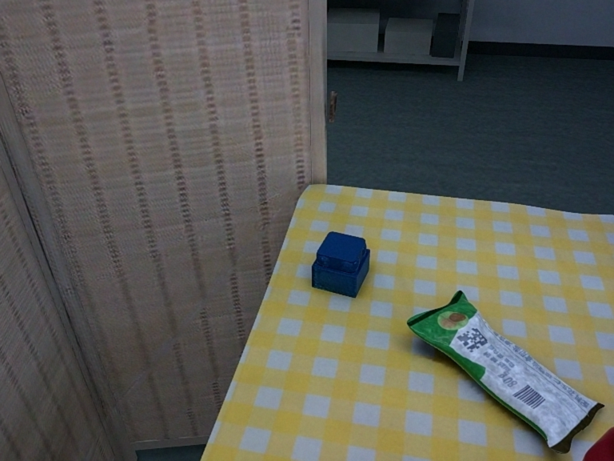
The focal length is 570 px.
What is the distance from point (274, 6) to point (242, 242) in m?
0.419

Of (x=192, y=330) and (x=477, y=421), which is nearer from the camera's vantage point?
(x=477, y=421)

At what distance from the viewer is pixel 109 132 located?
2.935ft

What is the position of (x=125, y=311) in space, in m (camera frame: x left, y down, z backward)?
(0.352, 0.158, -1.110)

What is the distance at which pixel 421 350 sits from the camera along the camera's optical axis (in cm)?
69.5

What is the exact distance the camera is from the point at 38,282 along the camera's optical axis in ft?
3.199

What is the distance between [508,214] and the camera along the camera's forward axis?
925 millimetres

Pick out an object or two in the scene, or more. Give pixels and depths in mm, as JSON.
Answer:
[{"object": "dark blue block", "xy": [344, 265], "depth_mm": 748}]

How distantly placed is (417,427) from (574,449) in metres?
0.158

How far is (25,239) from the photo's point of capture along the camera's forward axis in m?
0.931

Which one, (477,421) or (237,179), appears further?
(237,179)

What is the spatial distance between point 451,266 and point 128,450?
0.963m

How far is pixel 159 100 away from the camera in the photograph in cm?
88.1

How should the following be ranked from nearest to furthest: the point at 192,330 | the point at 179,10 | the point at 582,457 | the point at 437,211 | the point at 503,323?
the point at 582,457 → the point at 503,323 → the point at 179,10 → the point at 437,211 → the point at 192,330

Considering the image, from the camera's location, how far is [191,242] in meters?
1.040

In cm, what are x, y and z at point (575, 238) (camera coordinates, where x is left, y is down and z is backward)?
(-40.9, 1.2, -87.2)

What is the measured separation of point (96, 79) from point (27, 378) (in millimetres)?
493

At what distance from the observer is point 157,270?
1064 millimetres
